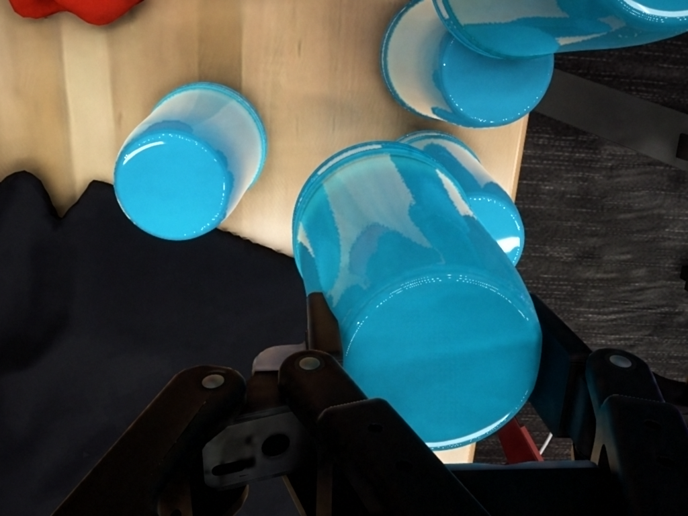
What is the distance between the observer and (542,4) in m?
0.17

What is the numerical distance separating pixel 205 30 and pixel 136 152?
129mm

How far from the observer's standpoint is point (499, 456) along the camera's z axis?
1712 millimetres

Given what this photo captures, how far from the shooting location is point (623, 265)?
153.7 centimetres

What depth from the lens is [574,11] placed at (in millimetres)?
155

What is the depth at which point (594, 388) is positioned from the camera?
0.382 feet

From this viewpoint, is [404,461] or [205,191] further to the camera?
[205,191]

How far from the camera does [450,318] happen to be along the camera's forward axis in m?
0.14

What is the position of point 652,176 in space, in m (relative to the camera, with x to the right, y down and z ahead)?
(0.743, -0.197, 1.462)

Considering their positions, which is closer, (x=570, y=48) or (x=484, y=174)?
(x=570, y=48)

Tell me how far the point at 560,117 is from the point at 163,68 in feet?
3.73

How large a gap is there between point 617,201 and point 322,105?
4.243 feet

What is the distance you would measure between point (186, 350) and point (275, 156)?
0.14 m

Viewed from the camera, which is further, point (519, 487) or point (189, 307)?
point (189, 307)

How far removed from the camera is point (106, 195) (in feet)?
1.25

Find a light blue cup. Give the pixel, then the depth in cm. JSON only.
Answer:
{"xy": [351, 234], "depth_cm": 16.6}

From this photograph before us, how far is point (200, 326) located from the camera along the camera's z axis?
15.47 inches

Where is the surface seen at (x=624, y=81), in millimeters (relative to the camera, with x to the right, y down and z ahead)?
(639, -402, 1382)
